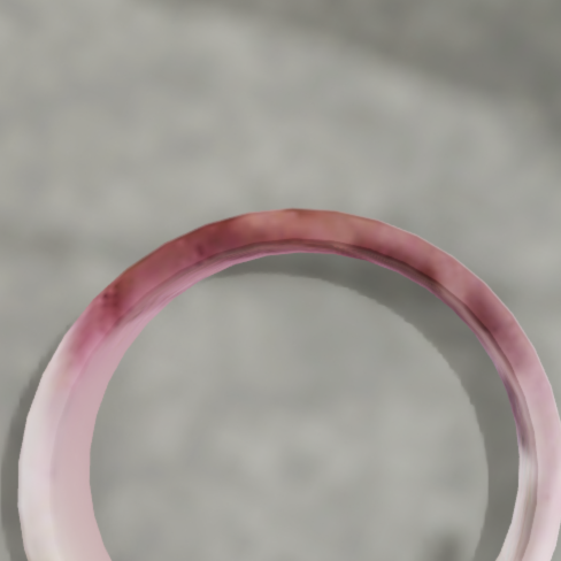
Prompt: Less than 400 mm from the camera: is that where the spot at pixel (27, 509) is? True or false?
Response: true

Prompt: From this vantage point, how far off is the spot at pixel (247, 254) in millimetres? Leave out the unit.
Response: 185

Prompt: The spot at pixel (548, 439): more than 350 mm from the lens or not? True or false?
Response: false

